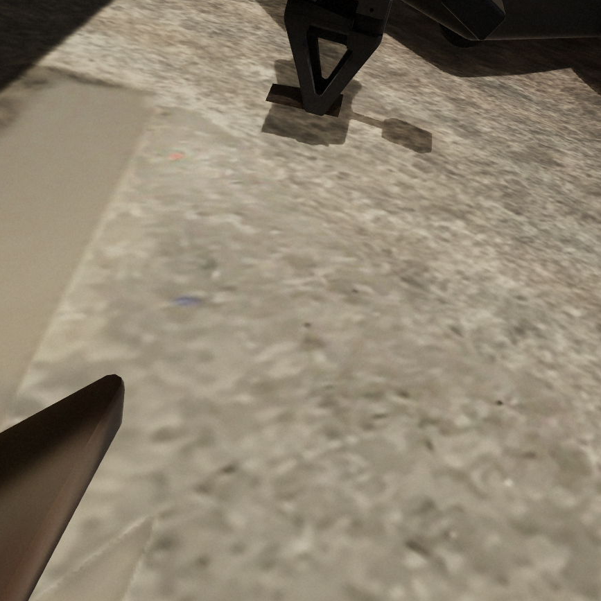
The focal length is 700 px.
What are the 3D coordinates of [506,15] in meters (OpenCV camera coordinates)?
(0.210, -0.291, 0.709)

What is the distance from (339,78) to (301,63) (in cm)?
2.9

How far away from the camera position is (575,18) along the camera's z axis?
0.780 metres

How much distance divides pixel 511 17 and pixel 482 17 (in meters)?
0.290

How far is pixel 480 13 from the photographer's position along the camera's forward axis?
1.510ft

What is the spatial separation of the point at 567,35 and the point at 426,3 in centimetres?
18.6

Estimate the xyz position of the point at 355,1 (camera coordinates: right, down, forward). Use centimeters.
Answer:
(4.0, -21.7, 50.5)

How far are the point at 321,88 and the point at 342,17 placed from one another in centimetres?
8.7

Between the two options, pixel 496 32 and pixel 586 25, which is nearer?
pixel 496 32

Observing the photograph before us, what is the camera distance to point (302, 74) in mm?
503

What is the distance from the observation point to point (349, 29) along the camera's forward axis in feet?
1.525

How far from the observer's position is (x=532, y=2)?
719 millimetres

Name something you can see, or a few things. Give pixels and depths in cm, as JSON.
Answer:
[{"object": "dark brown block", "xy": [292, 96], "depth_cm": 53.4}]

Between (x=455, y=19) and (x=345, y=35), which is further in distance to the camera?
(x=455, y=19)

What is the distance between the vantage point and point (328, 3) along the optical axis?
509 mm

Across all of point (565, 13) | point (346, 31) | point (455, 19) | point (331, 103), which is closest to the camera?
point (346, 31)

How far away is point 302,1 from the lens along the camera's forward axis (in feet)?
1.507

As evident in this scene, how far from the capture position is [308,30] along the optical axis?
0.476 metres
